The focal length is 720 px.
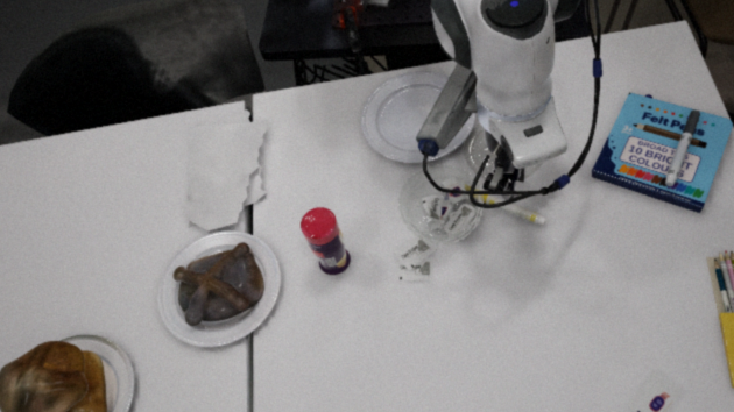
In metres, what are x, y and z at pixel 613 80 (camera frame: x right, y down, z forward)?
(0.402, -0.204, 1.175)

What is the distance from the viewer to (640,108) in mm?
1117

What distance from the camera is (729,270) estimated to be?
971 millimetres

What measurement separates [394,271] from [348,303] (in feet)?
0.266

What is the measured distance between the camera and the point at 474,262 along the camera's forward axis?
104.6 centimetres

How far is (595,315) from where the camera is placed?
976mm

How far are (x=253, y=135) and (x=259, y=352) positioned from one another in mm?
378

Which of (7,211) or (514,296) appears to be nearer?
(514,296)

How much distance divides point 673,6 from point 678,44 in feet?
1.478

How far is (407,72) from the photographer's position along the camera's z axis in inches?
49.37

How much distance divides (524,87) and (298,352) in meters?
0.489

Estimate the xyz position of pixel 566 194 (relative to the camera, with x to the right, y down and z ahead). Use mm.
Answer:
(300, -17, 1079)

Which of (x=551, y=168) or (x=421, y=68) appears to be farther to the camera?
(x=421, y=68)

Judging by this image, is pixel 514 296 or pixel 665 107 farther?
pixel 665 107

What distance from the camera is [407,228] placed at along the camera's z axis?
1093 millimetres

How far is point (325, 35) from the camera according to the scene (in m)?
1.320

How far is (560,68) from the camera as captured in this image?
3.955 feet
